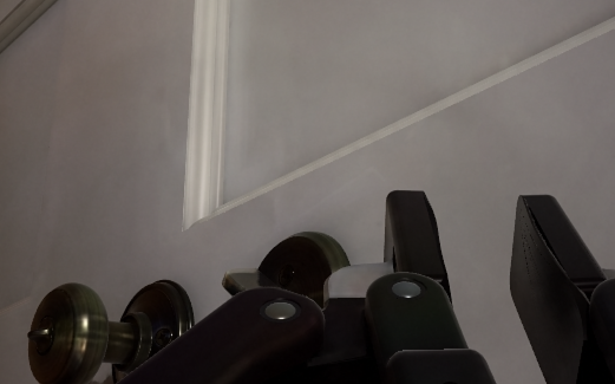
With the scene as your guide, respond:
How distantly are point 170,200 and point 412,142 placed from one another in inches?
6.95

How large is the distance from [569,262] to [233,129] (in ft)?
1.138

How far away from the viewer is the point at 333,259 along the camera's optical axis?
0.350m

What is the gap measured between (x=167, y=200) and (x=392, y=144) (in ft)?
0.556

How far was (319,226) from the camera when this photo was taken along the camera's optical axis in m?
0.373

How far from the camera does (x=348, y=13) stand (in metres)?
0.421

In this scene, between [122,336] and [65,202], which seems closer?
[122,336]

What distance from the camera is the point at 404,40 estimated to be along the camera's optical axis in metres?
0.385

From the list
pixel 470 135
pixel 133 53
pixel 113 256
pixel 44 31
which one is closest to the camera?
pixel 470 135

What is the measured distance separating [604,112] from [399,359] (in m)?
0.202

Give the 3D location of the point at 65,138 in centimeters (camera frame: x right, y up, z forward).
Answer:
(-16.6, 3.7, 60.5)

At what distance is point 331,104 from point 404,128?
7.2cm

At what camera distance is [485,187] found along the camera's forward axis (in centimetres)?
30.9

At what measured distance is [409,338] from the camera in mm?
113

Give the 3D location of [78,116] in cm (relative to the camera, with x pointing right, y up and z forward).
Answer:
(-15.6, 5.1, 59.8)

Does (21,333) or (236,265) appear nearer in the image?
(236,265)

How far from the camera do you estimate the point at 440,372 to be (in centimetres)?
9.8

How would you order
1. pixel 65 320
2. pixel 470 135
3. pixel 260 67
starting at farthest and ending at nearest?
pixel 260 67
pixel 65 320
pixel 470 135

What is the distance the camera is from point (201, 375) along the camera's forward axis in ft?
0.346

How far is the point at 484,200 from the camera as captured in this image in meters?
0.308

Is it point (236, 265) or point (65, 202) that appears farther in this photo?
point (65, 202)

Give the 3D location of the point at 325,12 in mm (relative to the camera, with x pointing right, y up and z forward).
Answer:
(9, 90, 436)

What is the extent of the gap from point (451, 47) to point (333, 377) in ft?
0.861
